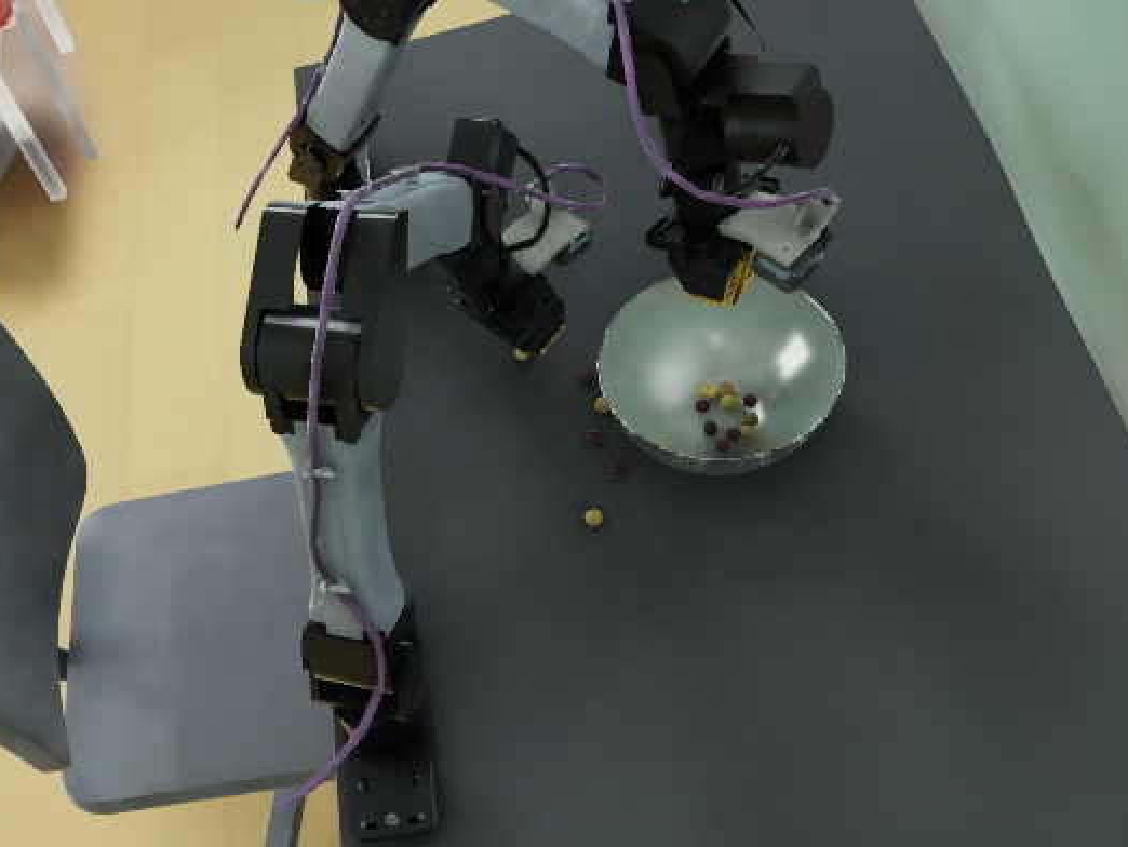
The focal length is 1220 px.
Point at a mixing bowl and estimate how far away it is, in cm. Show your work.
Position in the image: (645, 381)
Endpoints: (599, 378), (844, 372)
Span in the image = √((844 − 599)² + (378 − 372)²) = 245 px
Physical span ≈ 21.1 cm
Distance from the camera = focal length × physical span / span in the image = 1220 × 21.1 / 245 = 105.1 cm
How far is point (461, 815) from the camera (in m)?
1.003
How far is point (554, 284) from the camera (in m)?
1.268
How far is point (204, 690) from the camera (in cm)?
143.4
